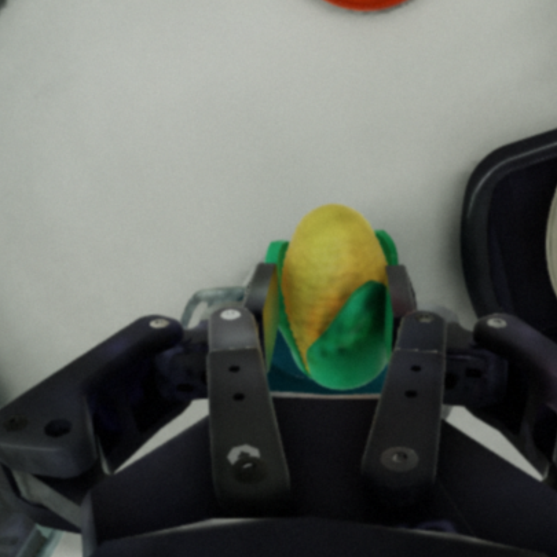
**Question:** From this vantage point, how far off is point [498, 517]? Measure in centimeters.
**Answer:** In this image, the depth of point [498, 517] is roughly 7.3 centimeters.

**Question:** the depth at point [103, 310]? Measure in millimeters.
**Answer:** Point [103, 310] sits 360 millimeters from the camera.

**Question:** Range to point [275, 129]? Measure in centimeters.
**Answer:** The distance between the lens and point [275, 129] is 30.1 centimeters.

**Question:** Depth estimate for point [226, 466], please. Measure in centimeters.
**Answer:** The depth of point [226, 466] is 8.1 centimeters.

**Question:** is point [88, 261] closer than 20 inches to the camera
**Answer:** yep

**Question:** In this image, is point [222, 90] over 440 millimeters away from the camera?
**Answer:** nope

